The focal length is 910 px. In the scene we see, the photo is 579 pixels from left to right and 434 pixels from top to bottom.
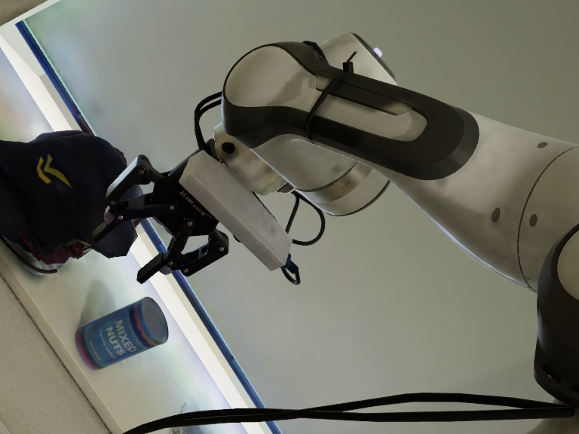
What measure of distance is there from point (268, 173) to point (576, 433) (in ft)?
1.593

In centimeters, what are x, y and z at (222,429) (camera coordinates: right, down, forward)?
(-12.5, 39.2, 167.4)

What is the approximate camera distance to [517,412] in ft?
1.516

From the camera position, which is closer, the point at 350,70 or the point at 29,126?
the point at 350,70

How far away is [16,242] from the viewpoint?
47.93 inches

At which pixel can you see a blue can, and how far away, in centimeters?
[112,342], 129.7 centimeters

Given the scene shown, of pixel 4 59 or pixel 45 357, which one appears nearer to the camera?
pixel 45 357

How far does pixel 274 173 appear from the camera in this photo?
89.8 cm

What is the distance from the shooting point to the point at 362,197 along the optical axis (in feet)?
2.688

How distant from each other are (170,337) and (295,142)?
3.096ft

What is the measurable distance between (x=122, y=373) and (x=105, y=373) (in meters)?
0.051

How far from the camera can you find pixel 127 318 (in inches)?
50.99

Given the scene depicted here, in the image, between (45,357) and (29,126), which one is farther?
(29,126)

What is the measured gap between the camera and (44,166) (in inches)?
47.41

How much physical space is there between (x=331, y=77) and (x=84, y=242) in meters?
0.643

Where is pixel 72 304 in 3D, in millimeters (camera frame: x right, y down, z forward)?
(-326, 132, 1354)

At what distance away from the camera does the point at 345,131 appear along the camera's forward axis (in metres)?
0.686

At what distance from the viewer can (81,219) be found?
48.26 inches
